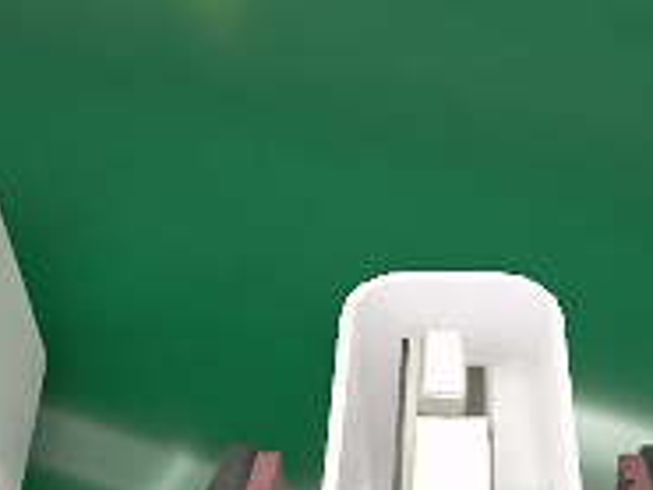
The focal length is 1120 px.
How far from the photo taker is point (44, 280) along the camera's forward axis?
0.716 ft

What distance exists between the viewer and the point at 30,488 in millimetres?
179

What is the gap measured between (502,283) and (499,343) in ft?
0.035

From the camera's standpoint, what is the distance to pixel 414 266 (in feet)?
0.703

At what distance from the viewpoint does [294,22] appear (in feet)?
0.951

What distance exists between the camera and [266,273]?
0.215m

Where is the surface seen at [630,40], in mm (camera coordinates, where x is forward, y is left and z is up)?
(275, -76, 51)

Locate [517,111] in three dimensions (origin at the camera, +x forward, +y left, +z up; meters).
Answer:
(0.253, -0.044, 0.030)

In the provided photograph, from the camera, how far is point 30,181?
0.243 meters

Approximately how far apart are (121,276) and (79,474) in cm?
4.8

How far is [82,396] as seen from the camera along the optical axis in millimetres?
194

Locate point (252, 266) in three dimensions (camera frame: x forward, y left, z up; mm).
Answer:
(217, 14, -4)

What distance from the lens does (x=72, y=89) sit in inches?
10.65

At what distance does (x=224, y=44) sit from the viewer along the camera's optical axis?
11.16 inches
